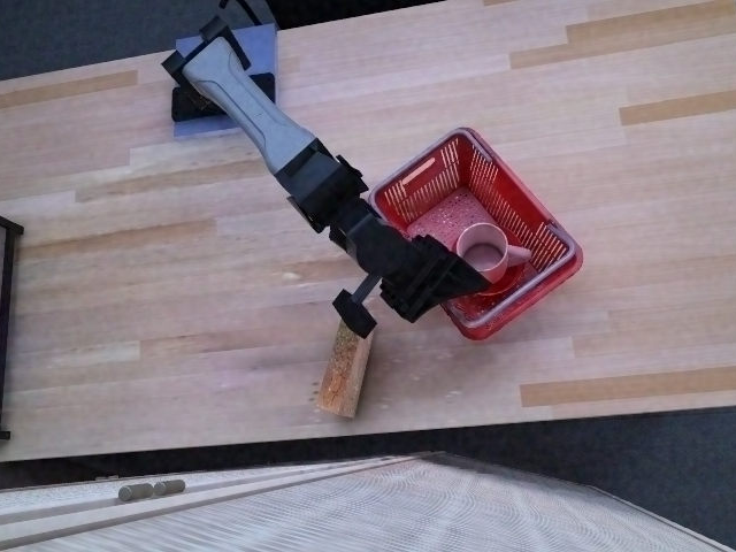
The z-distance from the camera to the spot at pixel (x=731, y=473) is 1649 millimetres.
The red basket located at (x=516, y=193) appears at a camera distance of 985 millimetres.
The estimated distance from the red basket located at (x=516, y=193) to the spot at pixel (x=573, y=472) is 1010 millimetres.
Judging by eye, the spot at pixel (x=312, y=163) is 750 millimetres from the camera.
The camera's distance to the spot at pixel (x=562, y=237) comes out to 914 millimetres.
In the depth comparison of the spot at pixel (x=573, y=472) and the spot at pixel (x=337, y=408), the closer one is the spot at pixel (x=337, y=408).
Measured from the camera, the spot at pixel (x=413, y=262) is 805 millimetres away.
